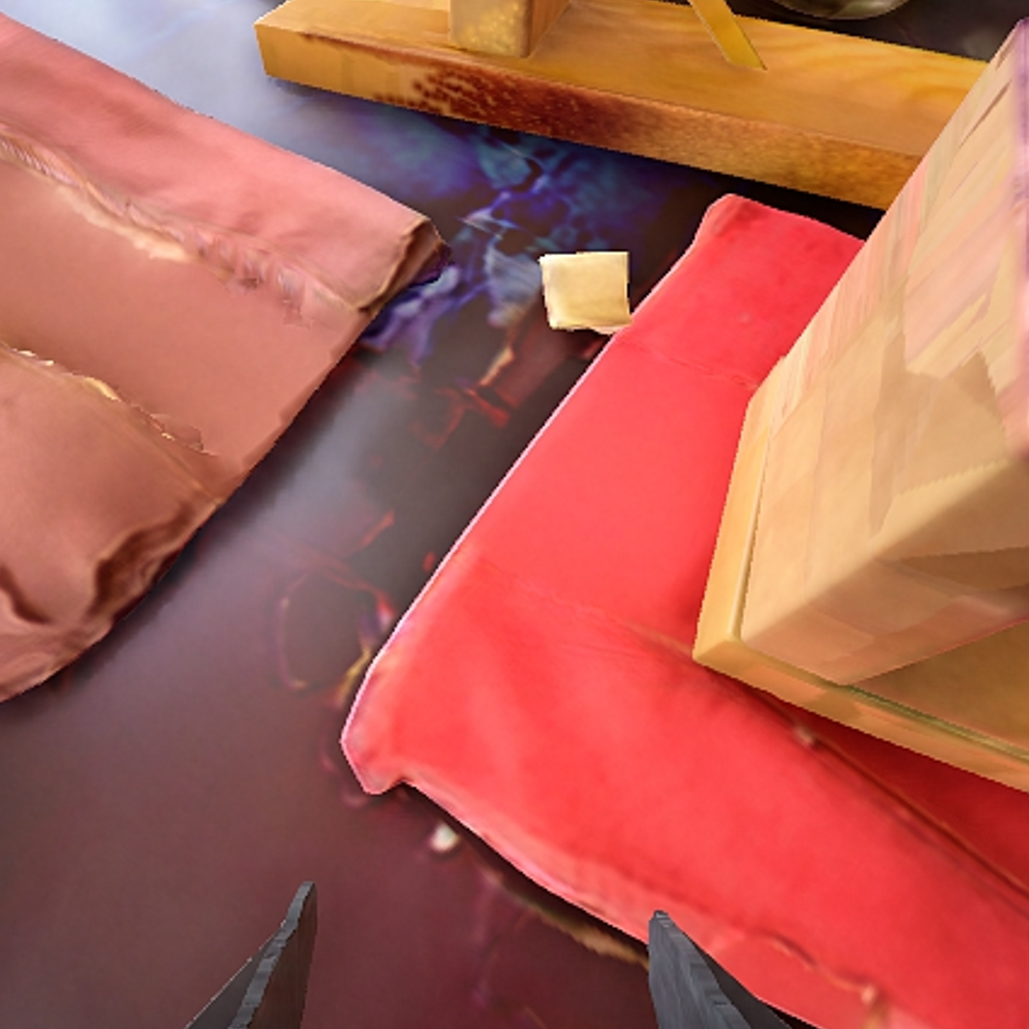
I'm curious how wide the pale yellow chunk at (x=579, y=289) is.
approximately 0.019 m

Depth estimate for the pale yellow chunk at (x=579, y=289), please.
approximately 0.162 m

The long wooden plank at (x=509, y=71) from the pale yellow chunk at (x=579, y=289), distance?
approximately 0.067 m

